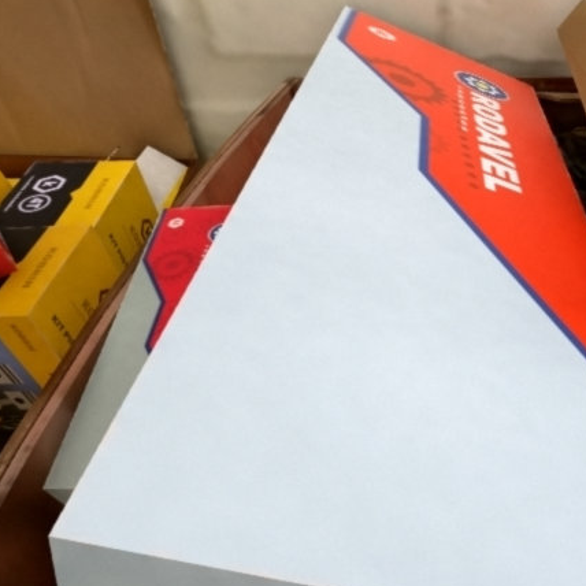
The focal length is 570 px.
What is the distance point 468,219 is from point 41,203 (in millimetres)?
265

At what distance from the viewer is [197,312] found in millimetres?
124

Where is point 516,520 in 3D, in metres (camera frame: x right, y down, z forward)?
(0.041, 0.042, 0.094)

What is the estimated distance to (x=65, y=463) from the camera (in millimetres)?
187

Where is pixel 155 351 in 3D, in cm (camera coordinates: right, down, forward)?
(-2.4, 1.2, 11.3)

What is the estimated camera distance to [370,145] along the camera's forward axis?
0.220m

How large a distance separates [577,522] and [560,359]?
0.054 metres

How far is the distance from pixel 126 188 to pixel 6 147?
17.2 cm

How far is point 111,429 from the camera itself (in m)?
0.096

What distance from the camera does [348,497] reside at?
9.2 centimetres

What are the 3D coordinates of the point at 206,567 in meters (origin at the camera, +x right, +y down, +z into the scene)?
(-0.012, 0.039, 0.079)

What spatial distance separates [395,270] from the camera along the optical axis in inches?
6.12

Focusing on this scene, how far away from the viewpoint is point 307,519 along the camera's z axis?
0.087 m

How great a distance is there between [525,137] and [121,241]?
232 millimetres

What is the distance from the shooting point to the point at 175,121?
46.8cm

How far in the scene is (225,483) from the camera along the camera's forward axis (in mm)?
91
